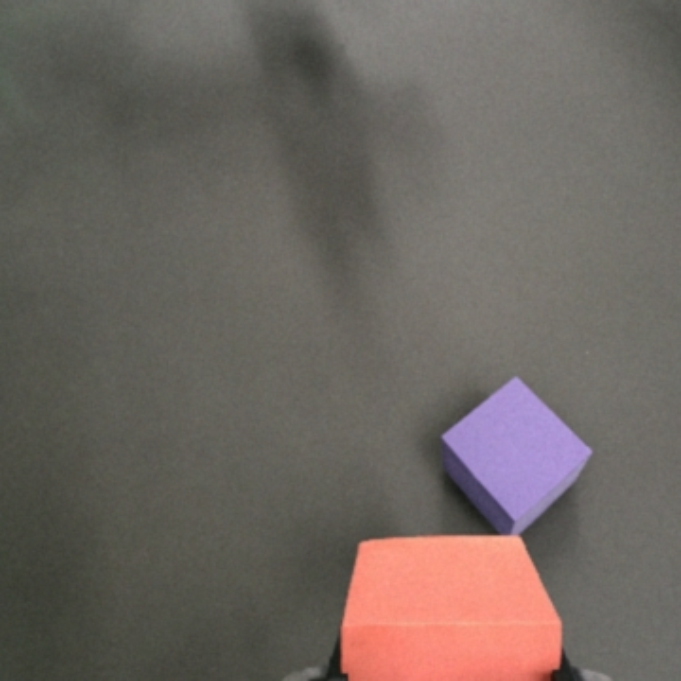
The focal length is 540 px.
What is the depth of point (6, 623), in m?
0.334
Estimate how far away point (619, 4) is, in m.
0.620
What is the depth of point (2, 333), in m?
0.442
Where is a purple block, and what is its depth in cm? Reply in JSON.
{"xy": [530, 468], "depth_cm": 30.3}
